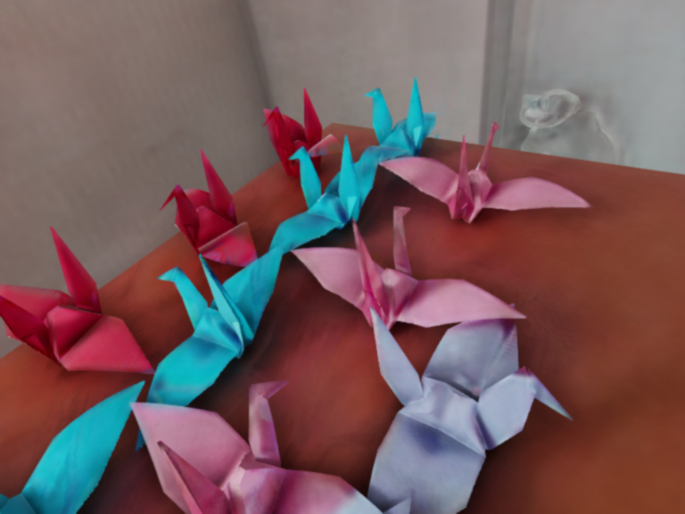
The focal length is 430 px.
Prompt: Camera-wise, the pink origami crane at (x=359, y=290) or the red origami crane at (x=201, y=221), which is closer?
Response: Weighing the pink origami crane at (x=359, y=290) against the red origami crane at (x=201, y=221) for camera distance, the nearer is the pink origami crane.

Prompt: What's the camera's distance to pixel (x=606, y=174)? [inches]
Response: The z-distance from the camera to pixel (x=606, y=174) is 11.5 in.

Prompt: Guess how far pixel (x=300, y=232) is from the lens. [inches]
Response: From the lens, pixel (x=300, y=232) is about 10.6 in away.

